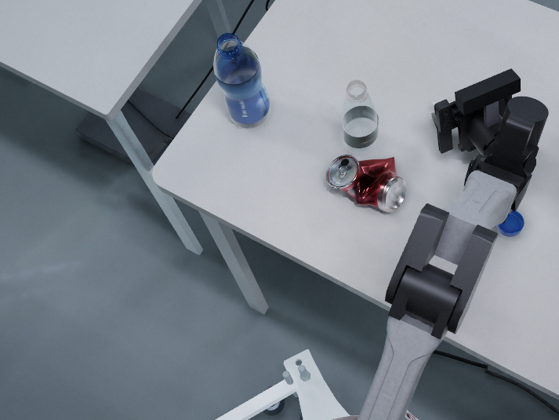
Q1. Of the surface at 106,20 and the crushed red soda can at 375,180, which is a longer way from the camera?
A1. the surface at 106,20

Q2. Estimate, in the real 3D scene, the distance from the plastic bottle at 241,93 to the crushed red soda can at 375,180. (Unit: meters)
A2. approx. 0.25 metres

Q3. Using depth, how far is the surface at 372,198 from the surface at 141,239? (Unit: meters)
A3. approx. 1.03 metres

